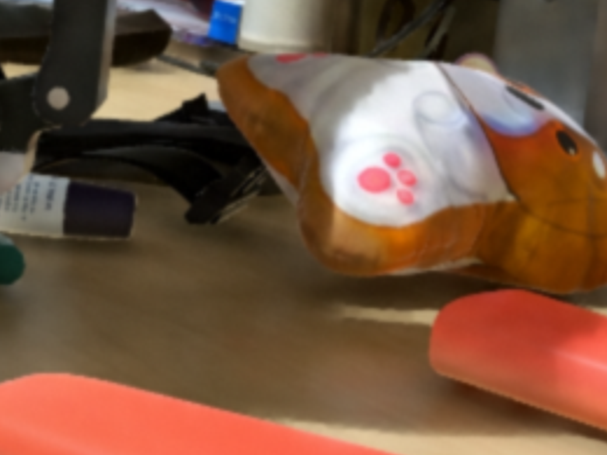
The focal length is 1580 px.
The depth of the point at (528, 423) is 35.2 centimetres.
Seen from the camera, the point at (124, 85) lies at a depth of 97.2 centimetres.
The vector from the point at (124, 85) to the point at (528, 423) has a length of 65.4 centimetres.
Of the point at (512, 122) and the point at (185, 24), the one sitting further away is the point at (185, 24).
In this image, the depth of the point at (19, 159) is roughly 34.7 centimetres.
